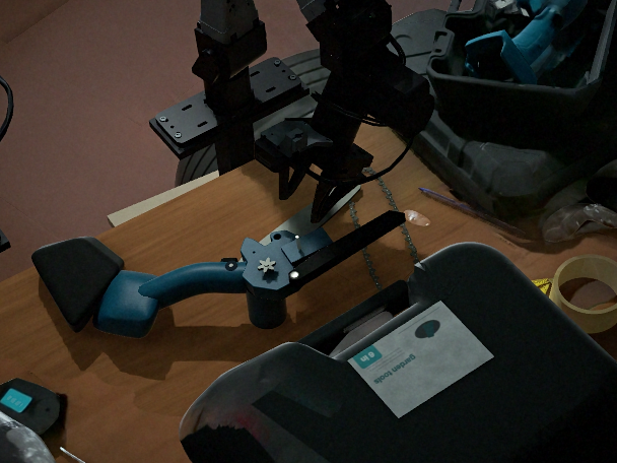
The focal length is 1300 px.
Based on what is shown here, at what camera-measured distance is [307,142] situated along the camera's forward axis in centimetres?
149.0

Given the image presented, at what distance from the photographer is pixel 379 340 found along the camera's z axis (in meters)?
1.325

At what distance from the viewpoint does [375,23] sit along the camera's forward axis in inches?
56.95

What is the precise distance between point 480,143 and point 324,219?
0.215 metres

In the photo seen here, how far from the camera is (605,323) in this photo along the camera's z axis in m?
1.485

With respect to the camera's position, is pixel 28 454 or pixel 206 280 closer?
pixel 28 454

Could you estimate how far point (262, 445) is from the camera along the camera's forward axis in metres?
1.256

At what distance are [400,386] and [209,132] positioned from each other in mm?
577

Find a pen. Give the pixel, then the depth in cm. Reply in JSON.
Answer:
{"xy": [480, 214], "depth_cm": 161.5}

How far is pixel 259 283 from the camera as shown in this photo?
1.465 metres

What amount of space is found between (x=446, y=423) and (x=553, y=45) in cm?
65.2

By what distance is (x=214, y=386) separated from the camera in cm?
131.7

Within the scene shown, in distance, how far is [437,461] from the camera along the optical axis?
1230 mm

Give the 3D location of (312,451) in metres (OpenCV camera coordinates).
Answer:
(0.003, 0.210, 1.244)

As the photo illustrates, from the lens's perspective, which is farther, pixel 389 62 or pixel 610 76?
pixel 610 76

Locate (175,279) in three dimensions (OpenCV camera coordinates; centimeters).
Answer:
(-15.3, 5.5, 149.2)

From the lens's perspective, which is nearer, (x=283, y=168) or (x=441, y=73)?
(x=283, y=168)

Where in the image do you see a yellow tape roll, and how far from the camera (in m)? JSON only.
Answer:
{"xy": [601, 272], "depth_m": 1.533}

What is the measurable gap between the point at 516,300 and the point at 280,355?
25.2 centimetres
